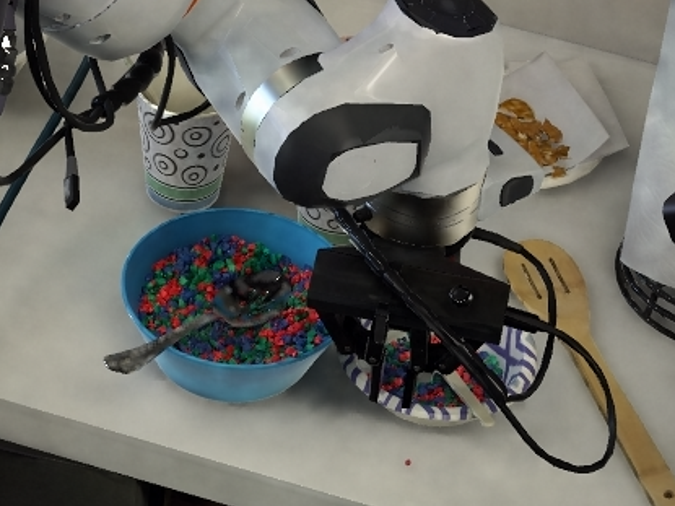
- Which lies at a shorter distance from the camera: the blue bowl at [142, 261] or the spot at [420, 8]? Format: JSON
- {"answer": "spot at [420, 8]"}
- The napkin at [596, 121] — depth? Answer in m. Format: JSON
- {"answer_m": 2.57}
- Guess how far the spot at [171, 446] is from the lens. Answer in m. Format: JSON
- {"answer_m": 2.32}
